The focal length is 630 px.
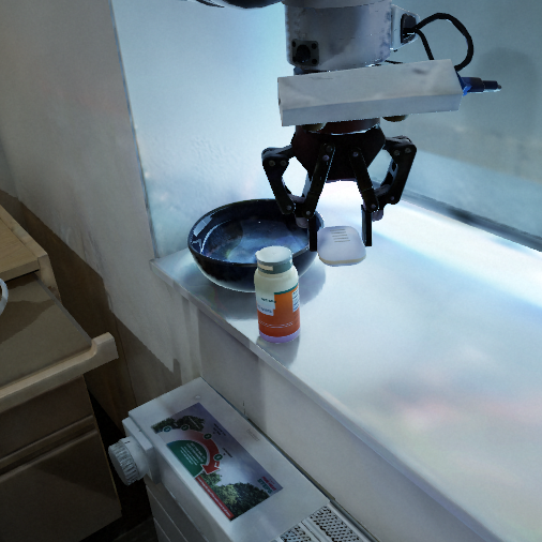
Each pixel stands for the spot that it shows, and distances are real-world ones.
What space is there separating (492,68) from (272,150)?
0.36m

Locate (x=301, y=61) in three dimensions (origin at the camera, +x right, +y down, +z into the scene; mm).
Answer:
(24, -162, 490)

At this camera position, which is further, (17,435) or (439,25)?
(17,435)

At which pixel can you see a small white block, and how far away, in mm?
(343, 243), 598 mm

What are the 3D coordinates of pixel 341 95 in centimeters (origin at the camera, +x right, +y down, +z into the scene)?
(5.0, -12.4, 45.0)

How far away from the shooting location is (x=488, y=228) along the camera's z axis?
2.762 feet

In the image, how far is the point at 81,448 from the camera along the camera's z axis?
1.24 metres

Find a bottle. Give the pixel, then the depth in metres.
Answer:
[272,261], 0.682 metres

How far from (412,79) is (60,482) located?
1086 millimetres

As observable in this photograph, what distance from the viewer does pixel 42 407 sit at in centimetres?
114.8

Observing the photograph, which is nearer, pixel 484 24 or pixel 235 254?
pixel 484 24

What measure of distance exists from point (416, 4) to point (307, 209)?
1.341ft

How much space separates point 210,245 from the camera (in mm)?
902

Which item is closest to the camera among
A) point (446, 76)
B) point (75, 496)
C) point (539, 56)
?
point (446, 76)

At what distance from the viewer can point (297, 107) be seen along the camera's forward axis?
444 mm

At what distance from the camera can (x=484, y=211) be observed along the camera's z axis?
2.765ft

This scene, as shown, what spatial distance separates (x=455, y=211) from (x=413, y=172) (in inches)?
3.50

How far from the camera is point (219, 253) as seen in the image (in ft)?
2.95

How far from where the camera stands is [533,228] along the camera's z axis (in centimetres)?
79.0
